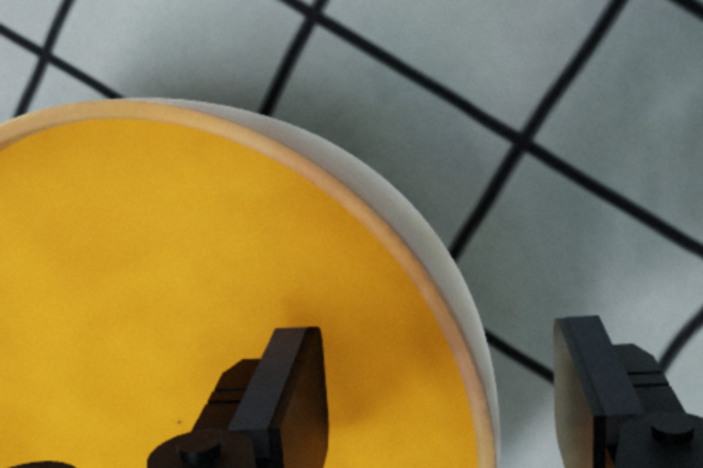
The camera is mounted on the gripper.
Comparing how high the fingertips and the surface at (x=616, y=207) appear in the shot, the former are lower.
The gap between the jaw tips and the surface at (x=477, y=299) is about 5.1 centimeters.
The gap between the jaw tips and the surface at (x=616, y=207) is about 5.9 centimeters.
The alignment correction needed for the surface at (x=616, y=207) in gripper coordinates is 3.5 centimeters to the right and 1.8 centimeters up.
